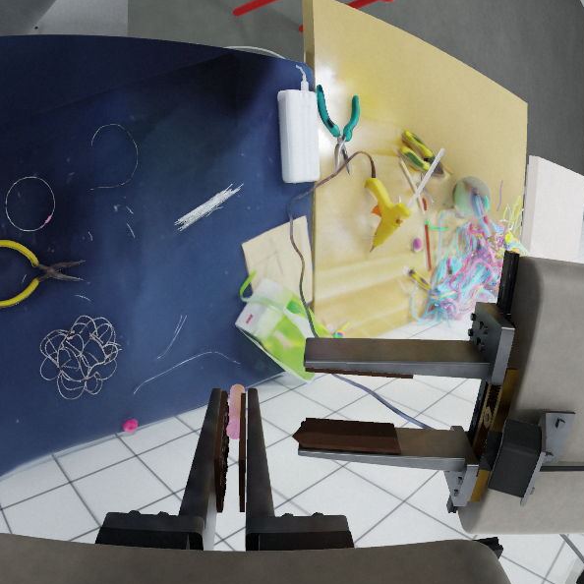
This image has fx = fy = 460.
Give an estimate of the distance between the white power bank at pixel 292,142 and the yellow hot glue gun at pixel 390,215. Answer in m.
roughly 0.263m
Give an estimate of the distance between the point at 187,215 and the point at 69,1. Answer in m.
roughly 0.582m
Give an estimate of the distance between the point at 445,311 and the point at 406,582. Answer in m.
roughly 1.135m
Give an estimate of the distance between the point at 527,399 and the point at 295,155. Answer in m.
roughly 0.592m
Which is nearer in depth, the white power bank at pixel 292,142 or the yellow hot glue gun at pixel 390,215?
the white power bank
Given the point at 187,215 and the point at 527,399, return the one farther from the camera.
the point at 187,215
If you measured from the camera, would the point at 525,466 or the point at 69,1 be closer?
the point at 525,466
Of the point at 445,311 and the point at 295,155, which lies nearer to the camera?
the point at 295,155
